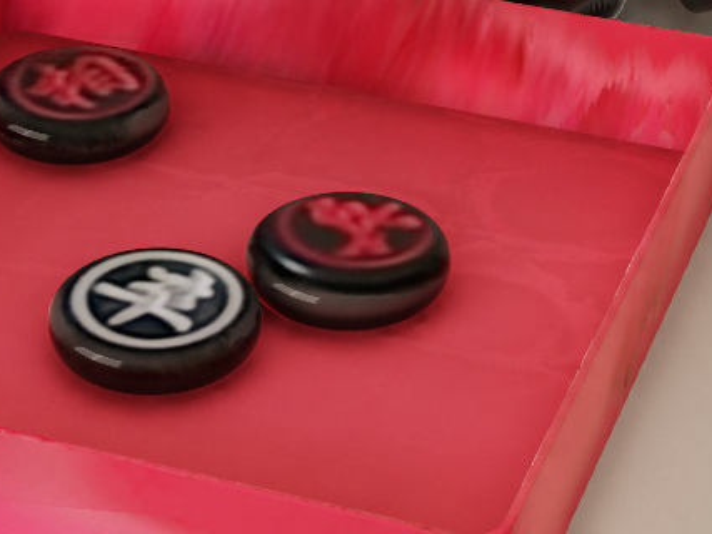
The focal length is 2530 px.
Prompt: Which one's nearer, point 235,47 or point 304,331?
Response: Point 304,331.

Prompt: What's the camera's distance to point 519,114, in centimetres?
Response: 62.1 centimeters.

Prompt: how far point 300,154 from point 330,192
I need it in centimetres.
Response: 3.9 centimeters.

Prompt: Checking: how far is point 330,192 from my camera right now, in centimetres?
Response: 57.1 centimeters.

